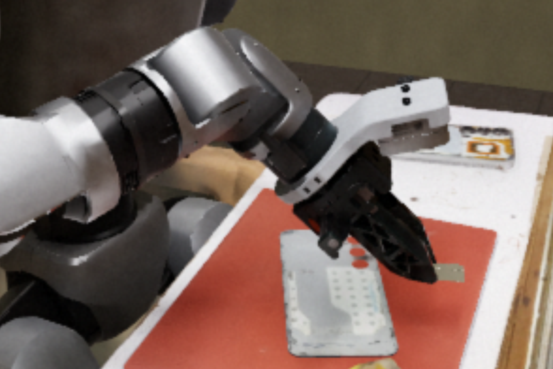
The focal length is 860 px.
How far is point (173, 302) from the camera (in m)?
0.630
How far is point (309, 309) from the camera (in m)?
0.613
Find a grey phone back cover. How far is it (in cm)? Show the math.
Location: (330, 305)
Edges: (284, 297), (383, 290)
Apparent span = √((383 − 284)² + (297 − 290)²) = 99 px
True span ≈ 7.2 cm
Distance from the camera = focal length × true span / apparent span = 860 × 7.2 / 99 = 62.5 cm
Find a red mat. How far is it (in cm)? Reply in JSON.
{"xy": [187, 351], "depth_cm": 58.1}
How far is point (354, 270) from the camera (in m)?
0.654
